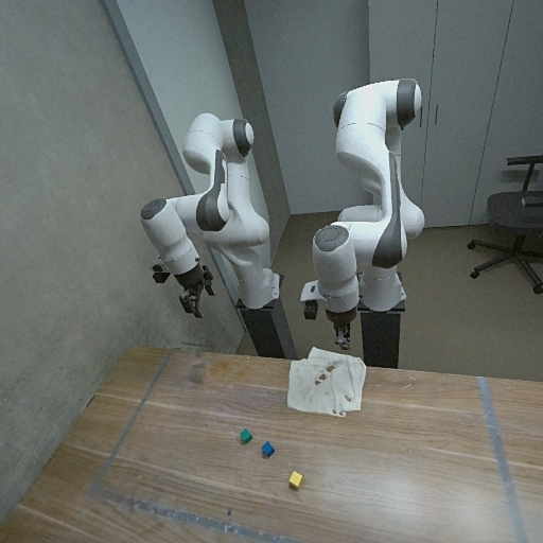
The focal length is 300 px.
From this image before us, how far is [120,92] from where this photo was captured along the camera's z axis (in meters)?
1.261

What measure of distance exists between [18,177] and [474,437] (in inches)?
56.70

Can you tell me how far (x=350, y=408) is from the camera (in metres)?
0.863

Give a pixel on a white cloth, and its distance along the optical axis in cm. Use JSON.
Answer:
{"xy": [303, 372], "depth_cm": 97.7}

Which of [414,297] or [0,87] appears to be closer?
[0,87]

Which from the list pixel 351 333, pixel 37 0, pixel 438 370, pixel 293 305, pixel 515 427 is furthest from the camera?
pixel 293 305

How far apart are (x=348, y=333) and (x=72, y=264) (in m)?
0.951

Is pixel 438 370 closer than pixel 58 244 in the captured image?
No

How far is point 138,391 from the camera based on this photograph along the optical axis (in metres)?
1.083

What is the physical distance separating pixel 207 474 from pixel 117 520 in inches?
9.78

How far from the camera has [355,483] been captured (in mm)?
729

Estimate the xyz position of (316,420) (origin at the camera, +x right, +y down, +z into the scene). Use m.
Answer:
(0.129, 0.427, 0.863)

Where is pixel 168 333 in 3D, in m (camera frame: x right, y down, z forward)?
(-0.518, 0.311, 1.512)

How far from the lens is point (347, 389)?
907 millimetres

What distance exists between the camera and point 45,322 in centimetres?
96.0

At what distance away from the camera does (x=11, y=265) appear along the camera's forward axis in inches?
34.46

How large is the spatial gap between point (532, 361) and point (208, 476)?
6.118 ft

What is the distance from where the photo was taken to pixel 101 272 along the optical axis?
1.157 metres
